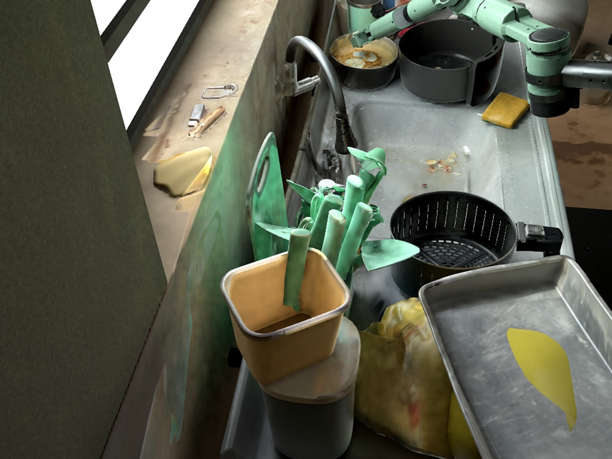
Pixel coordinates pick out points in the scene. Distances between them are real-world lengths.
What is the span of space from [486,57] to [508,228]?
511mm

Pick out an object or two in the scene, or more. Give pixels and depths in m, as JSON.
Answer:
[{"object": "black air fryer basket", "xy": [522, 237], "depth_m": 1.087}, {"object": "faucet spout", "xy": [343, 130], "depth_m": 1.188}, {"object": "air fryer pan", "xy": [445, 51], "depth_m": 1.706}, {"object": "green kitchen utensil", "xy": [342, 269], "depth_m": 0.909}, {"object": "yellow-tan tub", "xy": [250, 291], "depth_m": 0.826}]

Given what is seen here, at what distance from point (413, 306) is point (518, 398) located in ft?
0.76

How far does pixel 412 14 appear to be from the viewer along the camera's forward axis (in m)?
1.39

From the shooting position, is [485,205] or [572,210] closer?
[485,205]

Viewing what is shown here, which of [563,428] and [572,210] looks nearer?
[563,428]

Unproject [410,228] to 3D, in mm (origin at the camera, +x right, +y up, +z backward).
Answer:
(198, 2, -1236)

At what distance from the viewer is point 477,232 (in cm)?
123.4

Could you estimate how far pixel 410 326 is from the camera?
3.337 ft

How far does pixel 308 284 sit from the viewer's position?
33.75 inches

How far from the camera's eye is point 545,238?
3.555ft

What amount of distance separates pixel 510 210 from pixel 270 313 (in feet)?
2.15

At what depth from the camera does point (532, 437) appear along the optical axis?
0.85 m

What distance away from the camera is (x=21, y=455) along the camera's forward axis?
18.70 inches

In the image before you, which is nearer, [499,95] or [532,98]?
[532,98]

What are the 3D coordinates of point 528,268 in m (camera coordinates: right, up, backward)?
(0.343, -0.060, -1.008)

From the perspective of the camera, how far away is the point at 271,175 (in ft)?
3.17

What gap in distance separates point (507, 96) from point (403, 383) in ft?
2.90
